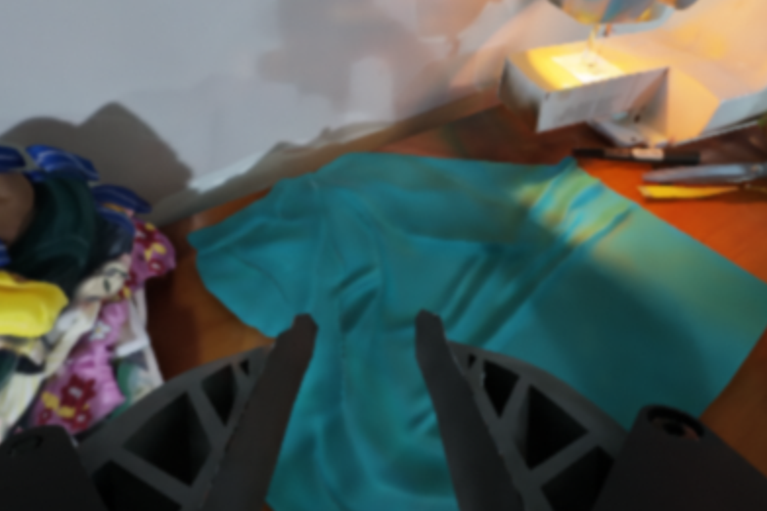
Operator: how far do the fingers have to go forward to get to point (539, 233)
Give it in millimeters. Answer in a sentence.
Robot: The forward distance from the fingertips along the gripper's pointing direction to point (539, 233) is 296 mm.
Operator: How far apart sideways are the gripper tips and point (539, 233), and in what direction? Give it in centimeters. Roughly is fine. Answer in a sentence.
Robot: With respect to the gripper tips, the lateral displacement of point (539, 233) is 18 cm right.
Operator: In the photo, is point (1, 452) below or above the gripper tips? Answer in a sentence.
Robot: Point (1, 452) appears below the gripper tips in the photo.
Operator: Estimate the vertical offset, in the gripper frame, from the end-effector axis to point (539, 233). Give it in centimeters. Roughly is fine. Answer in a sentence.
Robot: The up/down move of the end effector in its own frame that lines it up with point (539, 233) is 5 cm down.
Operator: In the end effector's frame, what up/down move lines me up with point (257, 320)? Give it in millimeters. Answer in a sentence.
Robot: The up/down move of the end effector in its own frame that lines it up with point (257, 320) is 99 mm down.
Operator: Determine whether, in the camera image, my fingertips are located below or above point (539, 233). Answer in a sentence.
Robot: In the camera image, the fingertips are below point (539, 233).
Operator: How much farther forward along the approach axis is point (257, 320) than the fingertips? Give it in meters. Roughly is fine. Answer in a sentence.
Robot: Measured along the approach axis, the fingertips are short of point (257, 320) by 0.23 m.
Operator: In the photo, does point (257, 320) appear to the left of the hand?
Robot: yep
